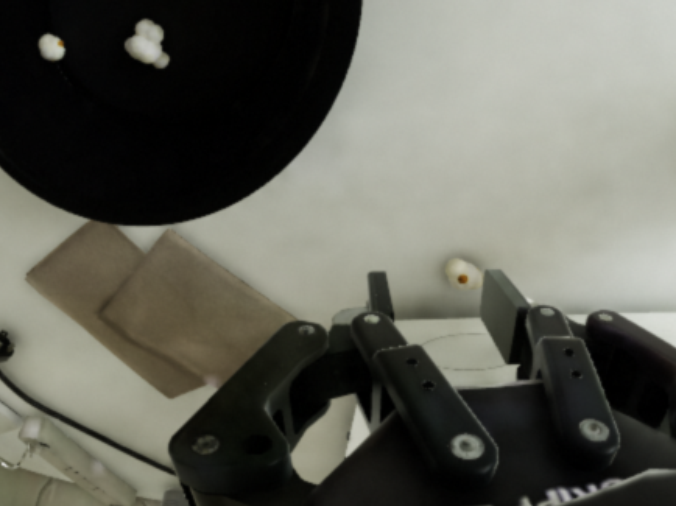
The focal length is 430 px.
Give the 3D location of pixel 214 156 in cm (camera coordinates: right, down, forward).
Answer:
(-5.3, -4.2, 17.7)

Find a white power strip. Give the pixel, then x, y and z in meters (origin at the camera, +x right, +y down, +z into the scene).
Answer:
(39, 425), at (-0.341, 0.195, 0.380)

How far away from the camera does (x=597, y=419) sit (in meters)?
0.068

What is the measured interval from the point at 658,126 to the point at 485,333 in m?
0.166

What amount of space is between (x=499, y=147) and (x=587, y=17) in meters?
0.084

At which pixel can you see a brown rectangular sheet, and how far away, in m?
(217, 337), 0.291 m

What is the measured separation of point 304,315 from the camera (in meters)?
0.284

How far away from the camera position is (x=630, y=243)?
0.247 m

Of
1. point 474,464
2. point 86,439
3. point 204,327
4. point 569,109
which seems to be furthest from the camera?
point 86,439

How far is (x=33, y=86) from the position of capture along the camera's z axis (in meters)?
0.162

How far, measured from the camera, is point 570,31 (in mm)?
169

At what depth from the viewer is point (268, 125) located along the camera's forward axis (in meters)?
0.163

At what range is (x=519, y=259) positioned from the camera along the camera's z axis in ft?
0.837

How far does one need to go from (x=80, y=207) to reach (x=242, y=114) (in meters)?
0.084

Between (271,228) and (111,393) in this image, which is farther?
(111,393)

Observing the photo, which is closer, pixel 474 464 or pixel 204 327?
pixel 474 464

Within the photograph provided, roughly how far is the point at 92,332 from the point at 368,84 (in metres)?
0.271

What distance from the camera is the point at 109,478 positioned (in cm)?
46.7

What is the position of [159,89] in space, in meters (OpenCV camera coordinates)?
(-0.086, -0.079, 0.186)
